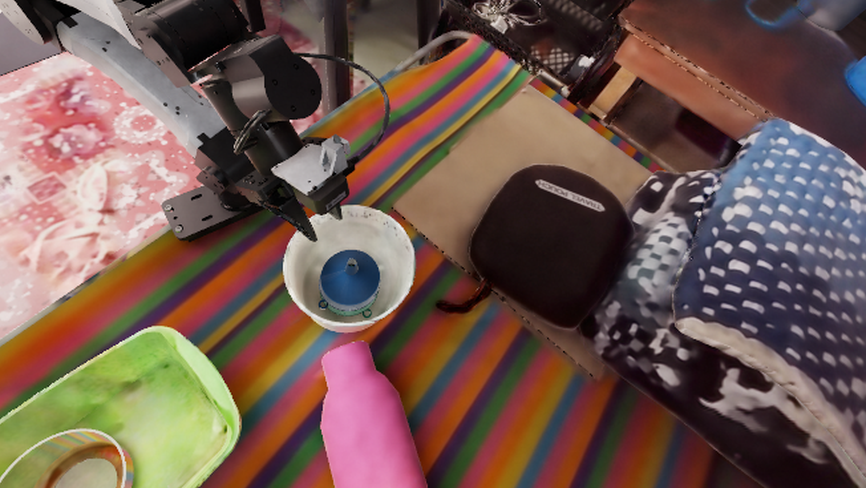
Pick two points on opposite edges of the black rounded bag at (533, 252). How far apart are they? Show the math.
Real span ≈ 22.1 cm
Edges: (478, 223), (605, 290)
Span in the image = √((605 − 478)² + (290 − 223)²) = 144 px
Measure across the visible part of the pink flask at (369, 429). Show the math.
Real span ≈ 9.4 cm
Edges: (324, 443), (406, 418)
Span in the image = √((406 − 324)² + (443 − 418)²) = 86 px
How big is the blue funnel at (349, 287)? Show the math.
Real span ≈ 8.3 cm
Edges: (349, 250), (349, 311)
Span in the image = 311 − 250 = 61 px
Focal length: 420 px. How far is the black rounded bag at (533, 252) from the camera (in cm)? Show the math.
Distance = focal length × real span ÷ span in the image = 420 × 22.1 ÷ 144 = 64.5 cm
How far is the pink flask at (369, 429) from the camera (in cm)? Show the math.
Distance = focal length × real span ÷ span in the image = 420 × 9.4 ÷ 86 = 45.9 cm
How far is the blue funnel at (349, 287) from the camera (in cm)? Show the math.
Distance = focal length × real span ÷ span in the image = 420 × 8.3 ÷ 61 = 57.1 cm
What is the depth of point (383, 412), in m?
0.475
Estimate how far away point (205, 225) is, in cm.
60.5
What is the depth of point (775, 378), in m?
0.438
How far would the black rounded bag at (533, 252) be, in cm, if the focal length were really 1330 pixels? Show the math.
Distance = focal length × real span ÷ span in the image = 1330 × 22.1 ÷ 144 = 204.1 cm
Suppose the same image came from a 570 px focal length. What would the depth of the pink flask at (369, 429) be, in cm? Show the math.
Distance = focal length × real span ÷ span in the image = 570 × 9.4 ÷ 86 = 62.3 cm
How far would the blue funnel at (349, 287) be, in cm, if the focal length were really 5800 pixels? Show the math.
Distance = focal length × real span ÷ span in the image = 5800 × 8.3 ÷ 61 = 789.2 cm
